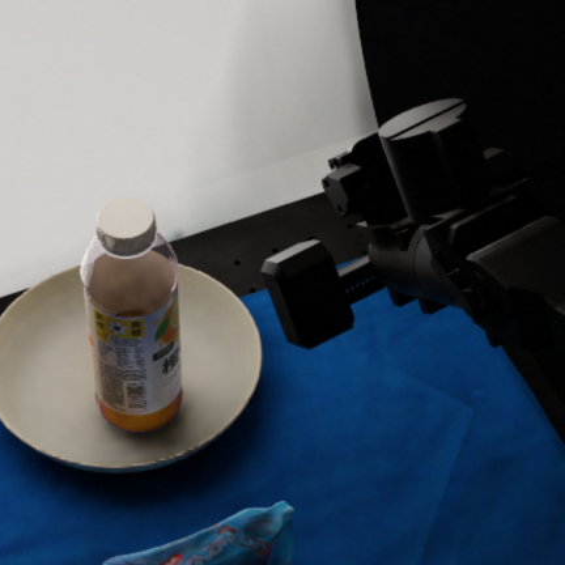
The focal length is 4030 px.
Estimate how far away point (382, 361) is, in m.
2.895
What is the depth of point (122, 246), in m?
2.728
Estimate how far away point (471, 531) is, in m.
2.784
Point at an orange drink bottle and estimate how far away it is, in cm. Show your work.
Pixel: (122, 332)
Opposite edges: (89, 333), (180, 329)
Apparent size = sqrt((180 - 89)**2 + (333 - 329)**2) = 91 px
Physical size ~ 6.4 cm
Distance = focal length * physical size / apparent size = 4030 * 6.4 / 91 = 283.4 cm
